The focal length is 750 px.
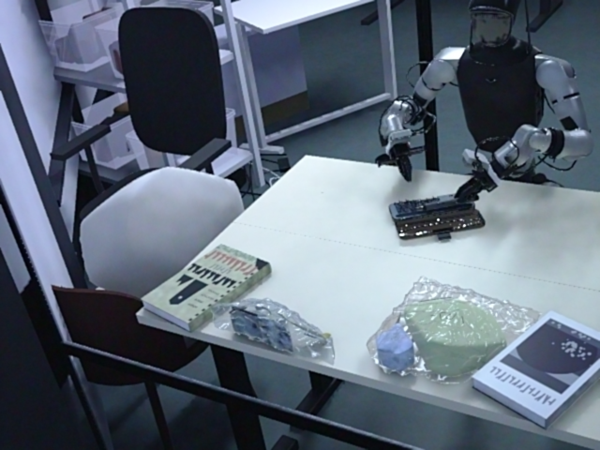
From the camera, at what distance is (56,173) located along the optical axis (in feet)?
9.40

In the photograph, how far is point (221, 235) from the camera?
1.93 meters

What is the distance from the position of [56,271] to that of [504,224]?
4.331ft

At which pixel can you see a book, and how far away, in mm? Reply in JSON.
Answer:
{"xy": [558, 369], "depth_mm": 1321}

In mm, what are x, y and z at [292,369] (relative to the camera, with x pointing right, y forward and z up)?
(-28, 2613, -505)

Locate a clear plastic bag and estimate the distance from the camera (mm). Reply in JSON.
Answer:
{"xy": [277, 317], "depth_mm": 1469}

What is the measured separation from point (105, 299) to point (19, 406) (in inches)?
40.22

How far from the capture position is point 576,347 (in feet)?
4.47

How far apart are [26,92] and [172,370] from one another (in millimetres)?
1384

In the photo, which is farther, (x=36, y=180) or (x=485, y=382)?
(x=36, y=180)

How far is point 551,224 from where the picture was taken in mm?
1758

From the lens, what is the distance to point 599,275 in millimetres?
1573

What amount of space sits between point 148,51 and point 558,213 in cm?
167.0

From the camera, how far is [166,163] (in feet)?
10.83

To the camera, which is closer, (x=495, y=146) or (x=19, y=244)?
(x=19, y=244)

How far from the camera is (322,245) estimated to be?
1.82 meters

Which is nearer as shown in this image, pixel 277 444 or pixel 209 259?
pixel 209 259

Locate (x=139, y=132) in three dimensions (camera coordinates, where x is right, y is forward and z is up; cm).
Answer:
(-63.9, 298.1, 36.7)

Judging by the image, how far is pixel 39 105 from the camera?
3.05 m
